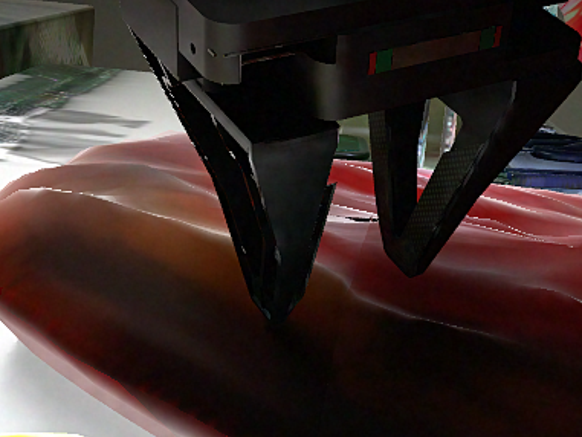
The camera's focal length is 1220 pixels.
| depth separation point (40, 237) to the black handled scissors at (564, 145) (m) | 0.668 |
| point (40, 237) to point (549, 97) dist (m) | 0.151 |
| distance point (497, 67) to the black handled scissors at (564, 145) (m) | 0.776 |
| point (497, 67) depth estimate (m) | 0.266 |
| distance camera to point (113, 313) (m) | 0.325 |
